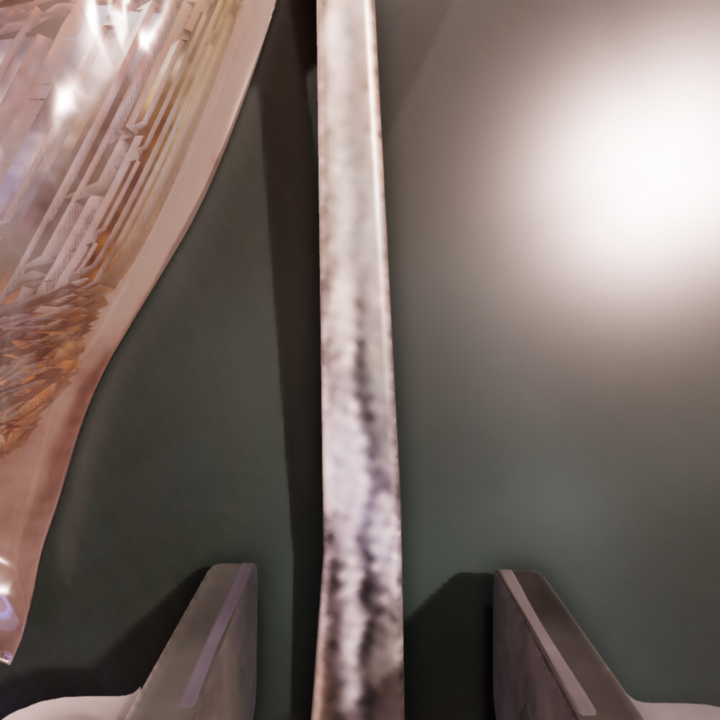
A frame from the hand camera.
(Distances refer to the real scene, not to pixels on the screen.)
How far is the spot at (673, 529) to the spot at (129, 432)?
About 8.1 centimeters.

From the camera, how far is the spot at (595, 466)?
Around 9.6 centimeters.

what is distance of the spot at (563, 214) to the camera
Somewhere near 9.7 centimeters.

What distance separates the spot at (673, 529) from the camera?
About 9.6 centimeters from the camera.

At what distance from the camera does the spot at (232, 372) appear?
Depth: 9.6 centimeters.

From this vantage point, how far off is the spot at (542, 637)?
The camera is 6.8 centimeters from the spot at (542, 637).

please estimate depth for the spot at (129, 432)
9.6 centimeters, roughly.

